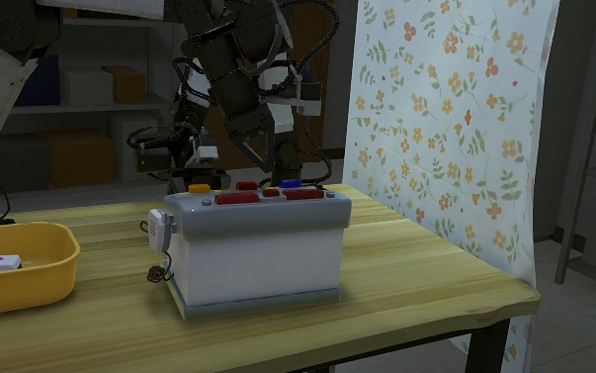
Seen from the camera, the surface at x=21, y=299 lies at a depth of 0.81 m.
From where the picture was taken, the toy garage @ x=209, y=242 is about 0.80 m away.
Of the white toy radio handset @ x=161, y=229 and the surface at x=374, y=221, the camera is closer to the white toy radio handset @ x=161, y=229.
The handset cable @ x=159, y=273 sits 0.87 m from the camera.
